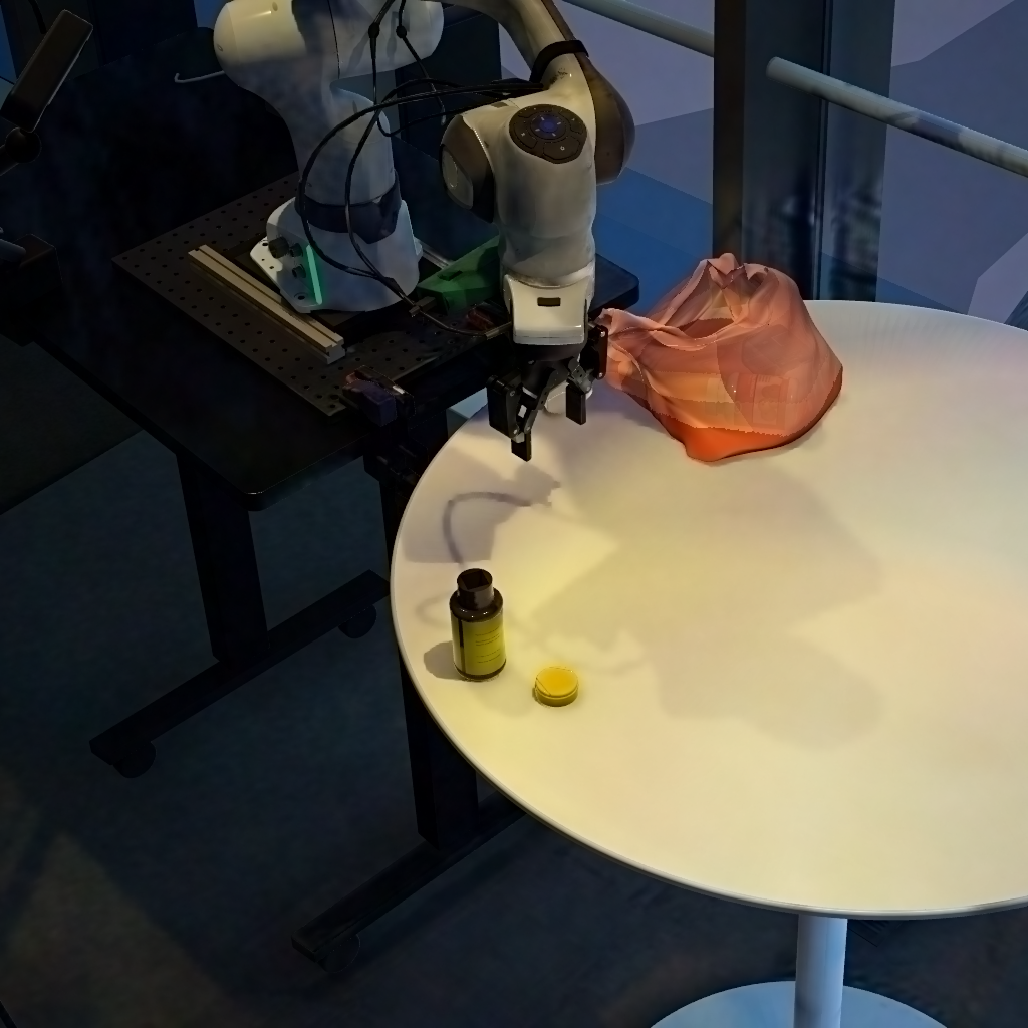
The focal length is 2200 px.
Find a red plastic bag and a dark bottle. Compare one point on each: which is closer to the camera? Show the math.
Red plastic bag: pixel (745, 320), depth ≈ 227.3 cm
Dark bottle: pixel (470, 637), depth ≈ 203.5 cm
Depths: 203.5 < 227.3
Closer: dark bottle
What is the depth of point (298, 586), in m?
3.79
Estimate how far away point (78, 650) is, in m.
3.70
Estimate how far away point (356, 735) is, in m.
3.51
